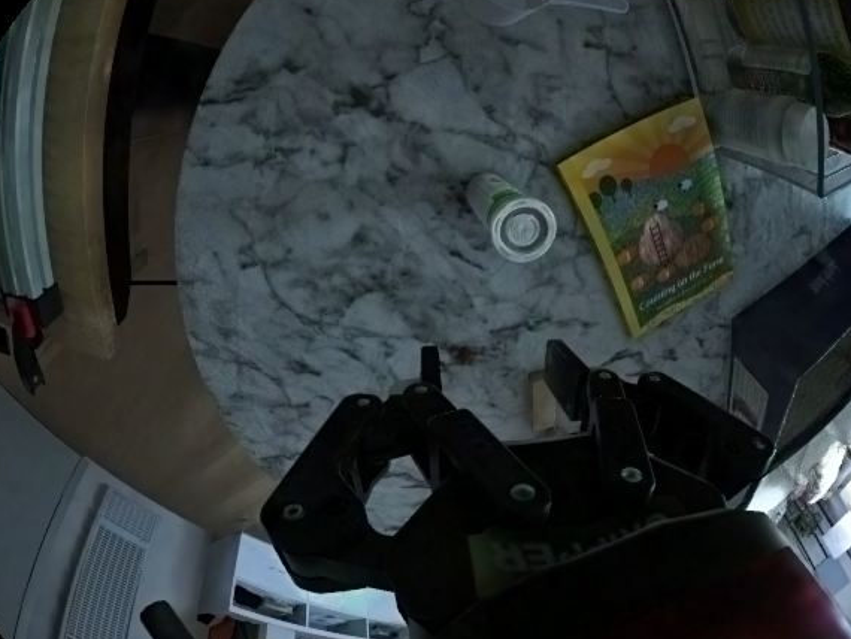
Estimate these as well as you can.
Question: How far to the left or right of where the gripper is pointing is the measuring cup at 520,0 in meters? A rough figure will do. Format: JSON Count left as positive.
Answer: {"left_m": -0.03}

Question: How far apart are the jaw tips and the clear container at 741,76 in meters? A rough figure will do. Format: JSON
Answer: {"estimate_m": 0.25}

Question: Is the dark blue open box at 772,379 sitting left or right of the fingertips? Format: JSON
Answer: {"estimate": "right"}

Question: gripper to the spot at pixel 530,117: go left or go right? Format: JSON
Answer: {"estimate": "right"}

